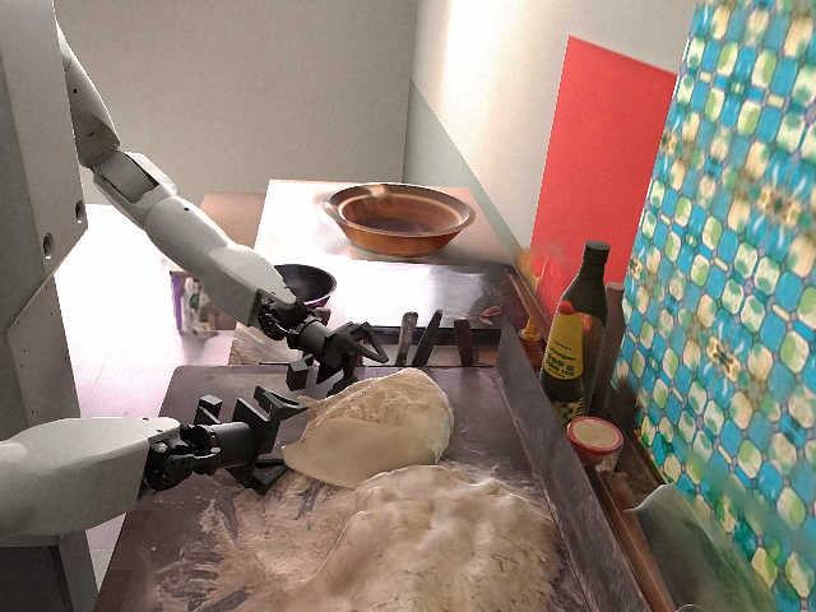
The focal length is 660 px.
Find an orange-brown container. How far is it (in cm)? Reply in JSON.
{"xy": [366, 225], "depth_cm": 179.4}
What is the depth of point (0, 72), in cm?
69.1
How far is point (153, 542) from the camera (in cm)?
83.6
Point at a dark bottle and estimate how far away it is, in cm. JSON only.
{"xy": [569, 381], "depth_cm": 95.4}
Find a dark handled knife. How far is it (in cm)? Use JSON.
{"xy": [431, 335], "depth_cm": 123.2}
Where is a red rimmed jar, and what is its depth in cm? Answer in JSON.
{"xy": [601, 444], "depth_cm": 87.1}
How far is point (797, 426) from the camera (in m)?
0.693
